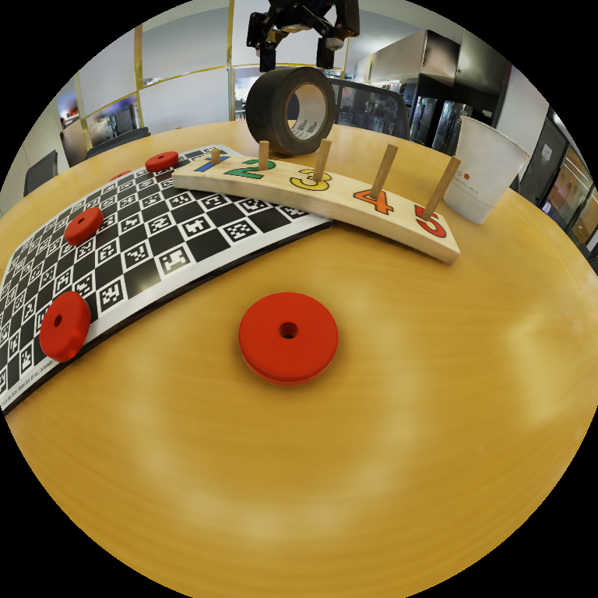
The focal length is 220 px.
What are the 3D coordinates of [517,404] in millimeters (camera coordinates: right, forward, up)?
(119, 66, -58)

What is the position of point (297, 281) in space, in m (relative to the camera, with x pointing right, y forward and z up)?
(-0.001, 0.106, 0.009)

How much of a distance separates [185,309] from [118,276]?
0.05 meters

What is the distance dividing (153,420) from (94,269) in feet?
0.32

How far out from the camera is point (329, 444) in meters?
0.06

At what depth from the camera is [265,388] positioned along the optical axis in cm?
7.4

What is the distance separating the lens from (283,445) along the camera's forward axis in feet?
0.20

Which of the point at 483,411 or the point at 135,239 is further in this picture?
the point at 135,239

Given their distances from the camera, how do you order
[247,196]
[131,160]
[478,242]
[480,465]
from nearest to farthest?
[480,465] → [247,196] → [478,242] → [131,160]

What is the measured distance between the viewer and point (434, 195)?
115 mm

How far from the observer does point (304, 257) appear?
11.7cm

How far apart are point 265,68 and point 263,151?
0.20 metres

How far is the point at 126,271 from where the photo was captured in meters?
0.09

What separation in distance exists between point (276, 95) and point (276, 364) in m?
0.24

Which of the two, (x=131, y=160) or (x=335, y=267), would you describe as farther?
(x=131, y=160)

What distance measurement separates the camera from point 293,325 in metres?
0.08

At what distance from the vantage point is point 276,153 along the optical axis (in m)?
0.24
